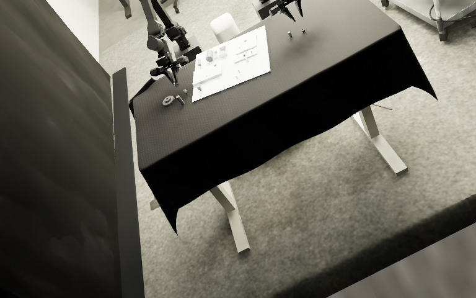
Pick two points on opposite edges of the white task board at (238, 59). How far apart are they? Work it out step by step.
Real span ≈ 37.8 cm
Opposite edges: (193, 78), (267, 48)
Apparent span = √((267 - 193)² + (78 - 48)²) = 80 px
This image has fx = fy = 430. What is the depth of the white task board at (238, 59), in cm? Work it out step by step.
Depth = focal length · real span / apparent span = 430 · 37.8 / 80 = 203.2 cm
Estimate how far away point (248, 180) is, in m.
2.615
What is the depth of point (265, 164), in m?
2.644
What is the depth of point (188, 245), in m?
2.496
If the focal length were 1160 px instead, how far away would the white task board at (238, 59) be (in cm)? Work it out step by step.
Depth = focal length · real span / apparent span = 1160 · 37.8 / 80 = 548.1 cm
